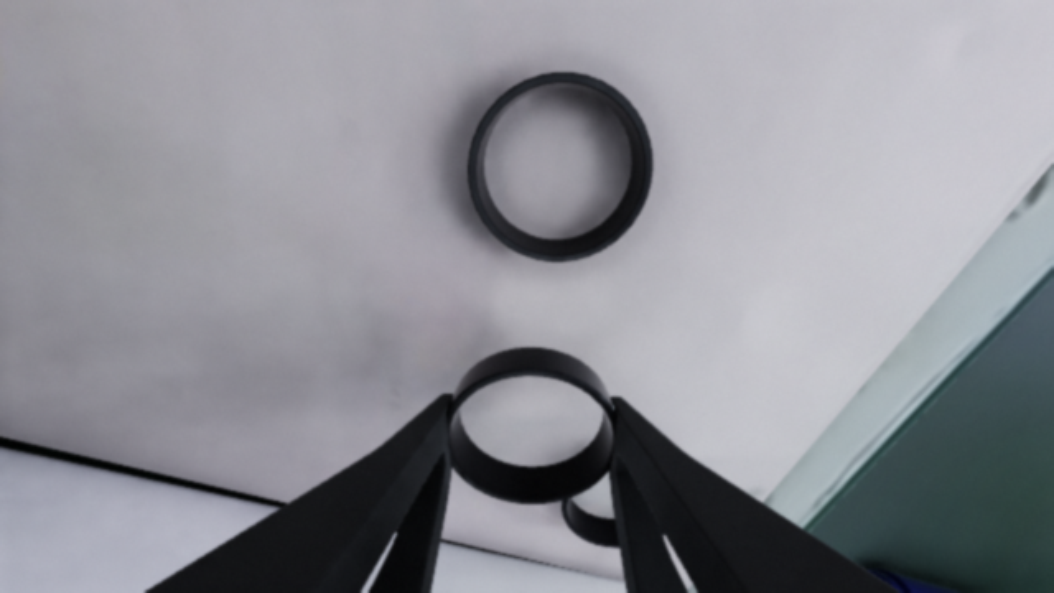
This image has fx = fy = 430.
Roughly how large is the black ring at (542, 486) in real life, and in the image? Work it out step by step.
Real size ≈ 4.1 cm
Edge pixels: (446, 425), (615, 425)
Size in pixels = 615 − 446 = 169 px
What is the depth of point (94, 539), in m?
0.138
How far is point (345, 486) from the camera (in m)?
0.065
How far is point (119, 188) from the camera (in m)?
0.114
